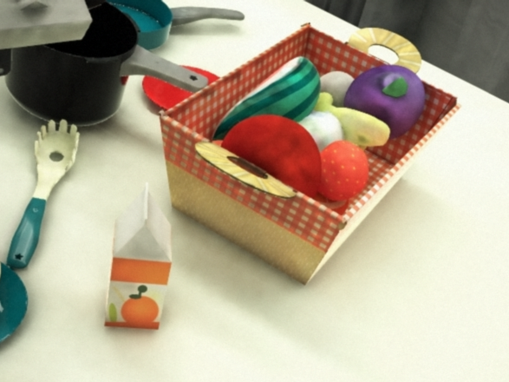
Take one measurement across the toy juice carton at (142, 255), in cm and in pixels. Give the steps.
Actual size ~ 4.1 cm
Edge pixels: (111, 252), (171, 259)
Size in pixels = sqrt((171 - 111)**2 + (259 - 252)**2) = 60 px
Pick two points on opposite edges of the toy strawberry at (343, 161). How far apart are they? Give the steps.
Actual size ~ 5.3 cm
Edge pixels: (342, 200), (345, 140)
Size in pixels = sqrt((345 - 342)**2 + (200 - 140)**2) = 60 px
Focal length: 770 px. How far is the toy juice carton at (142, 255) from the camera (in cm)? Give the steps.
Depth = focal length * actual size / size in pixels = 770 * 4.1 / 60 = 52.6 cm
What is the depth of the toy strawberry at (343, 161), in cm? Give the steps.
Depth = focal length * actual size / size in pixels = 770 * 5.3 / 60 = 68.0 cm
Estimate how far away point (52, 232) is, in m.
0.62
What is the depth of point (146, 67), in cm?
69.5
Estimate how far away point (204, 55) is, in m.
0.89
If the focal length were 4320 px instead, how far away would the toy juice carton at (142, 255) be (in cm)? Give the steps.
Depth = focal length * actual size / size in pixels = 4320 * 4.1 / 60 = 295.2 cm
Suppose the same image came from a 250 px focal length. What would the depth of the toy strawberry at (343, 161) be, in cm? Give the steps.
Depth = focal length * actual size / size in pixels = 250 * 5.3 / 60 = 22.1 cm
